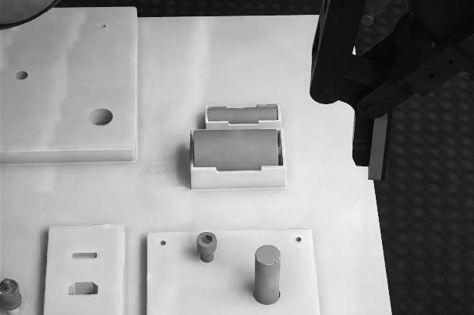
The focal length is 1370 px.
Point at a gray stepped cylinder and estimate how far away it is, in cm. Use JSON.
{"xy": [12, 289], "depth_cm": 85.6}
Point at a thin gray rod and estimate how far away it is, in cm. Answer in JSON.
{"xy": [221, 114], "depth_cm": 97.7}
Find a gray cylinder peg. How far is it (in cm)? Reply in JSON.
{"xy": [269, 295], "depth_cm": 87.1}
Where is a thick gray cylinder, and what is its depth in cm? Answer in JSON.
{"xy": [253, 156], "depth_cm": 93.6}
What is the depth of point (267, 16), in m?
1.07
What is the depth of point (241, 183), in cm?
94.7
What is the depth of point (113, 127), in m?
0.97
